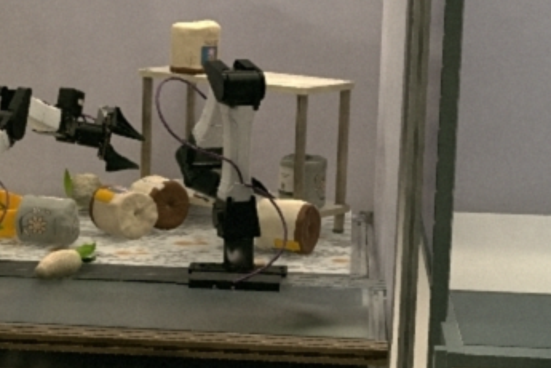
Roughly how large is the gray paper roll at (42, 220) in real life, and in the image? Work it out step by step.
True size ≈ 14.6 cm
Opposite edges: (14, 220), (79, 220)
Apparent size = 79 - 14 = 65 px
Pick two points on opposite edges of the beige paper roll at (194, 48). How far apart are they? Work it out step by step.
True size ≈ 11.7 cm
Opposite edges: (194, 73), (196, 22)
Apparent size = √((196 - 194)² + (73 - 22)²) = 51 px
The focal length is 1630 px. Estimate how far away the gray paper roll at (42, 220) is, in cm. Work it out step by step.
Distance from the camera = focal length · true size / apparent size = 1630 · 14.6 / 65 = 366.1 cm
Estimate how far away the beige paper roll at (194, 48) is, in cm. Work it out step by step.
Distance from the camera = focal length · true size / apparent size = 1630 · 11.7 / 51 = 373.9 cm
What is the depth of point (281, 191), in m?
3.723
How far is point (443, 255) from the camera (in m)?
2.987
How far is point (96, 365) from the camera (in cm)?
297.0
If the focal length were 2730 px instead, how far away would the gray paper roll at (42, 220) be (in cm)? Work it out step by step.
Distance from the camera = focal length · true size / apparent size = 2730 · 14.6 / 65 = 613.2 cm
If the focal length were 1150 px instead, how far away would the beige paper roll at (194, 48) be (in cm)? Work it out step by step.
Distance from the camera = focal length · true size / apparent size = 1150 · 11.7 / 51 = 263.8 cm
